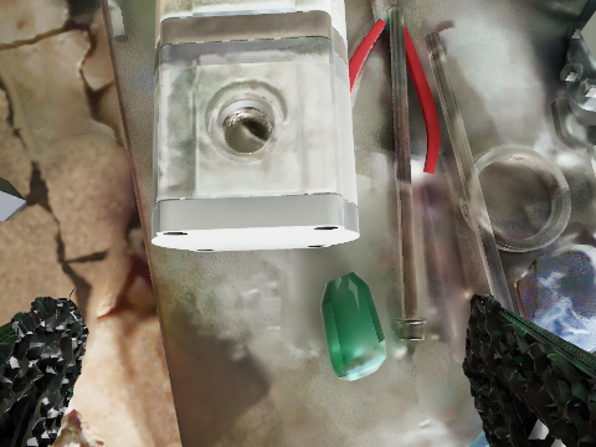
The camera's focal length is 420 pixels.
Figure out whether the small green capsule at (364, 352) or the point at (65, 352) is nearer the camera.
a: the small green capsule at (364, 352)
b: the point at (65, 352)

b: the point at (65, 352)

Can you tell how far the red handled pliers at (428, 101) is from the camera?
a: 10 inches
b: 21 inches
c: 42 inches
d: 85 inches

a: 10 inches

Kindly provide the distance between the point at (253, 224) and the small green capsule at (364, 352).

4 inches

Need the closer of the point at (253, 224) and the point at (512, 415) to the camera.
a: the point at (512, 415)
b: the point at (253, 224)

a: the point at (512, 415)

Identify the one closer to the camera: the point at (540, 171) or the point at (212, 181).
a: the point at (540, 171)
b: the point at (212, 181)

b: the point at (212, 181)

